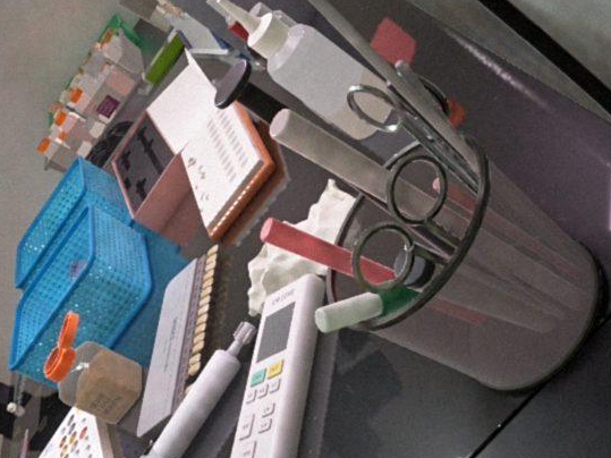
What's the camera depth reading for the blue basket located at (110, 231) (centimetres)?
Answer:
79.1 cm
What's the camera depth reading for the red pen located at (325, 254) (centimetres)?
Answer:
34.2 cm
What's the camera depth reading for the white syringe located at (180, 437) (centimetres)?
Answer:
53.3 cm
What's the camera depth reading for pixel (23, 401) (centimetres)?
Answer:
88.8 cm
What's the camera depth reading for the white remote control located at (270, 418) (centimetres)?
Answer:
45.2 cm
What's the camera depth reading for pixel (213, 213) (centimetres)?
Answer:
67.2 cm
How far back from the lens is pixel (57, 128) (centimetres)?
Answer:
168.7 cm
